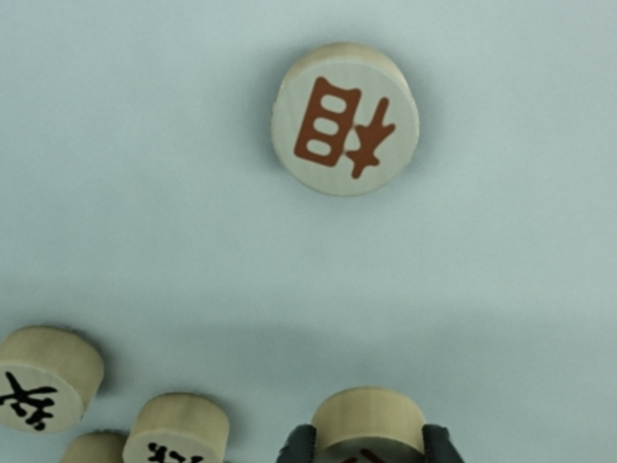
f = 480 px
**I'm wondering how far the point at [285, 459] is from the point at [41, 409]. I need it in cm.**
About 6.6 centimetres apart.

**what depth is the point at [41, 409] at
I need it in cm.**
Somewhere near 12.1 centimetres.

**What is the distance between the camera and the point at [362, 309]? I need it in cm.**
The depth is 11.7 centimetres.

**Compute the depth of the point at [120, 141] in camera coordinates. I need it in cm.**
I'd estimate 9.7 centimetres.

